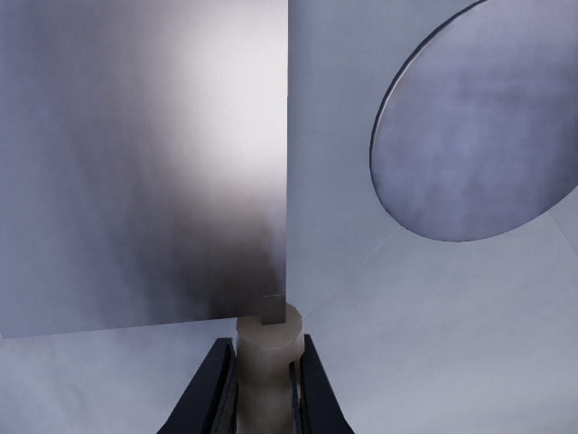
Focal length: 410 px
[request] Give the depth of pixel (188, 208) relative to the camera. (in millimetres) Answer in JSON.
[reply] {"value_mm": 83}
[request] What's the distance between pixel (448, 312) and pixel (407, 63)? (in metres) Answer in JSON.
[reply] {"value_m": 0.104}
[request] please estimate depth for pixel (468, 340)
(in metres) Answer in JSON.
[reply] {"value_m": 0.179}
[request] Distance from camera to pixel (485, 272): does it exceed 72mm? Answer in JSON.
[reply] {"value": true}
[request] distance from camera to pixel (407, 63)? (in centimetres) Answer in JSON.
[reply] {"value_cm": 10.7}
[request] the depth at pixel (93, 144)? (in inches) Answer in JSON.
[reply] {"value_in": 2.9}
